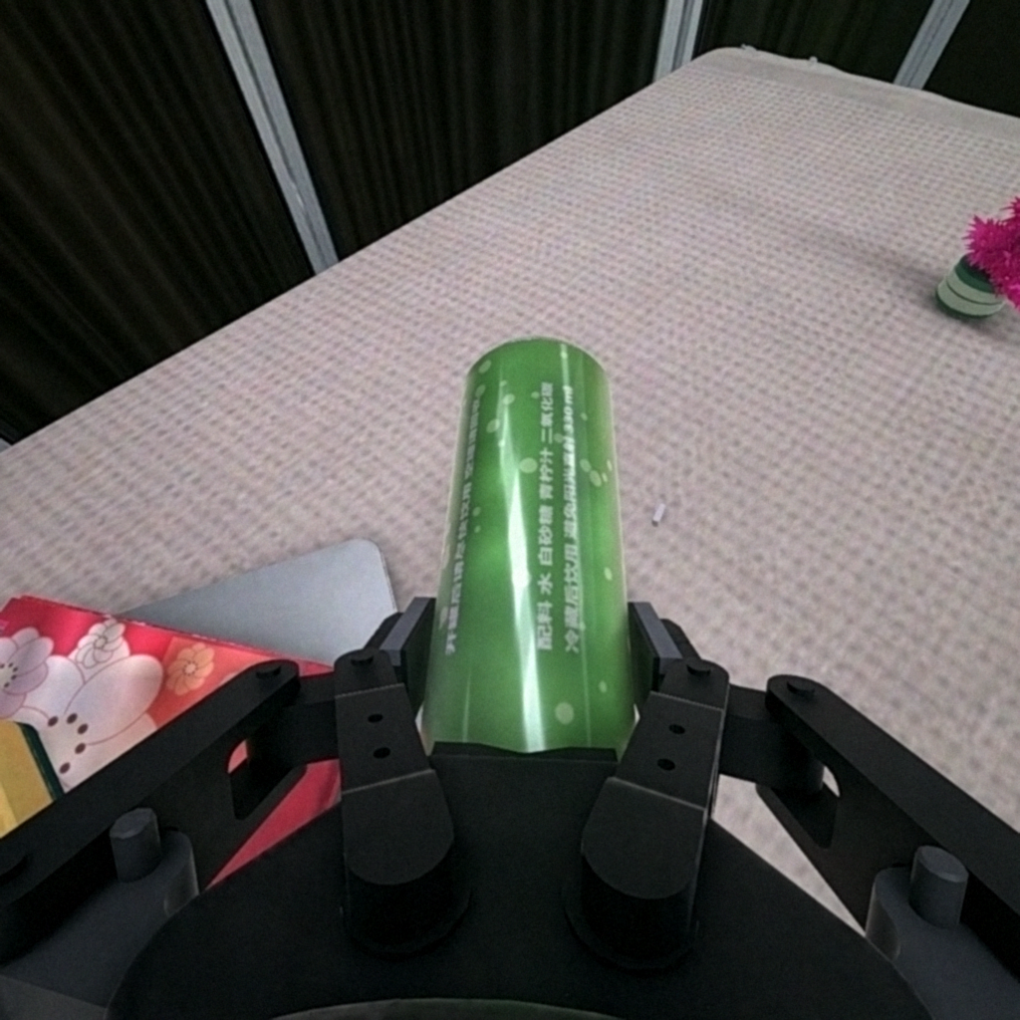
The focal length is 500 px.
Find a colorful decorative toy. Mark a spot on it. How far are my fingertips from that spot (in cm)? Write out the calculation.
Where the fingertips would meet: at (530, 633), depth ≈ 15.2 cm
Colorful decorative toy: at (991, 264), depth ≈ 30.7 cm
Forward = object depth − fingertip depth = 30.7 − 15.2 = 15.5 cm
Right of the fingertips ≈ 28.8 cm
Down from the fingertips ≈ -18.7 cm
Total distance = √(forward² + right² + down²) = √(15.5² + 28.8² + (-18.7)²) = 37.7 cm
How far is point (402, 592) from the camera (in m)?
0.249
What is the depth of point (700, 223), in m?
0.398
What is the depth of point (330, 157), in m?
0.769
